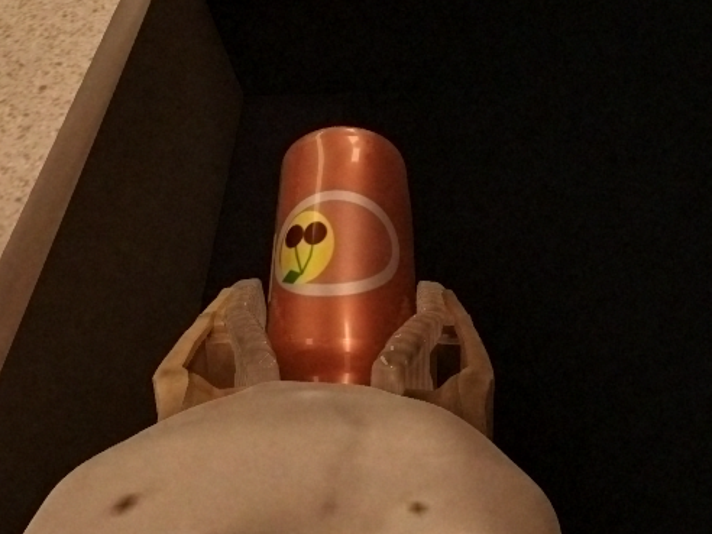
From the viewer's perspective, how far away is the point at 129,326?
7.48 inches

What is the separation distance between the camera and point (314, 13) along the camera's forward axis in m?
0.272

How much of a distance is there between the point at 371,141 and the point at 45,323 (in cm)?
14.4

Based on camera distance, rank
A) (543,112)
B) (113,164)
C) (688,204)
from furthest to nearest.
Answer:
(543,112)
(688,204)
(113,164)

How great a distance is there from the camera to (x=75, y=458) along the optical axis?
6.26 inches

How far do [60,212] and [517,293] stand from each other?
236 mm

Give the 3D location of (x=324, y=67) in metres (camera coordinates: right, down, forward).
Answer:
(-0.024, -0.159, 0.311)

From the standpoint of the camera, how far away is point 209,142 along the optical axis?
27.3cm

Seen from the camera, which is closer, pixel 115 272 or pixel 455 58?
pixel 115 272

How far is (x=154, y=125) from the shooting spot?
208 mm

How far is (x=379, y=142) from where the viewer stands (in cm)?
18.4

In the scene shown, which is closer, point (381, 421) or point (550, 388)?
point (381, 421)

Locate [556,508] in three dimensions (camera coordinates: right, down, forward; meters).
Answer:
(0.101, 0.120, 0.201)

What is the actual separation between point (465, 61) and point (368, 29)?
0.262 ft

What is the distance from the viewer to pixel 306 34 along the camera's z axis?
0.286 metres

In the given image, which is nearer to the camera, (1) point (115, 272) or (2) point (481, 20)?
(1) point (115, 272)

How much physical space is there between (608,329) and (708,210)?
0.393 ft

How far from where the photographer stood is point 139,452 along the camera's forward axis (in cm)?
6.6

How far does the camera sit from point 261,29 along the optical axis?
0.284 meters

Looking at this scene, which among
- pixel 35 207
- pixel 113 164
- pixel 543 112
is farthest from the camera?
pixel 543 112

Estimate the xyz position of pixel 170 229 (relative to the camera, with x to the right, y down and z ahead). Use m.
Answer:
(-0.103, -0.022, 0.224)

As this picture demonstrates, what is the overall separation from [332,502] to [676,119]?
0.378 m

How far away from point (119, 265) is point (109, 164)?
4.5 centimetres
